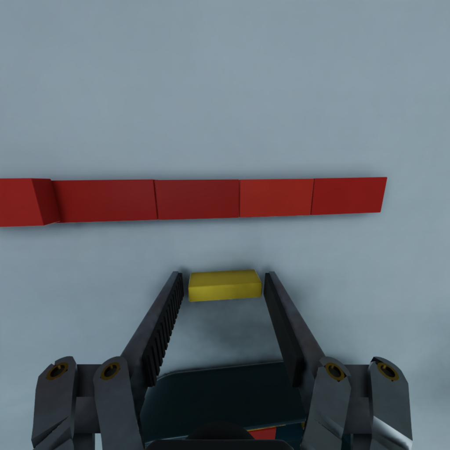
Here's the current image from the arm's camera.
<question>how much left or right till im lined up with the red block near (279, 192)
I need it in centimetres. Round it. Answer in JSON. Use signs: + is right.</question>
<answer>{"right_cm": 4}</answer>
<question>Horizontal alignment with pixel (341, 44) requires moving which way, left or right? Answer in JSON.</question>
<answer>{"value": "right"}</answer>
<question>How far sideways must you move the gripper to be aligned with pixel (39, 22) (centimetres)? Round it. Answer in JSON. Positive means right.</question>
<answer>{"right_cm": -11}</answer>
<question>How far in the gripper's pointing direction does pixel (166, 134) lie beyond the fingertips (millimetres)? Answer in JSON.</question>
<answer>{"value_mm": 14}</answer>
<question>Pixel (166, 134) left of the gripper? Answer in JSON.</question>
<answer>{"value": true}</answer>
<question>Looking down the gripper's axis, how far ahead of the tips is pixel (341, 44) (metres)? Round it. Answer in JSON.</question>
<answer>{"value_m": 0.03}</answer>
